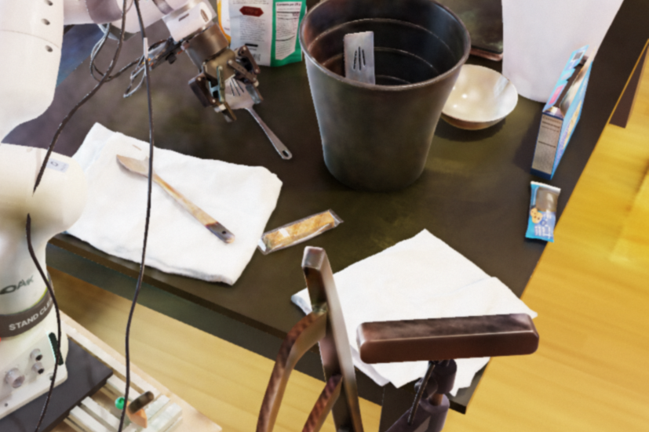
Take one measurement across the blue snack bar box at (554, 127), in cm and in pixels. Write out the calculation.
Real size ≈ 23.3 cm
Edge pixels: (533, 174), (587, 56)
Size in pixels = √((587 - 533)² + (174 - 56)²) = 130 px
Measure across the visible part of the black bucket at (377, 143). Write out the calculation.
Real size ≈ 24.3 cm
Edge pixels: (313, 103), (459, 72)
Size in pixels = √((459 - 313)² + (103 - 72)²) = 149 px
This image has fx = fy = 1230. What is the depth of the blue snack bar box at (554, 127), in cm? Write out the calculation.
Distance = focal length · real size / size in pixels = 1230 · 23.3 / 130 = 220.5 cm
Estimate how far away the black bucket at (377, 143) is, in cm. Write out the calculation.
Distance = focal length · real size / size in pixels = 1230 · 24.3 / 149 = 200.6 cm
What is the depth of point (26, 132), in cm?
223.2
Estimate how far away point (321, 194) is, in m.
2.116
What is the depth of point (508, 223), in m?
2.067
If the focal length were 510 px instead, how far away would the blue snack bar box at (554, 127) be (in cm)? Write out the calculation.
Distance = focal length · real size / size in pixels = 510 · 23.3 / 130 = 91.4 cm
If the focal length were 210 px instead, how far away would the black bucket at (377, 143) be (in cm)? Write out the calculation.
Distance = focal length · real size / size in pixels = 210 · 24.3 / 149 = 34.2 cm
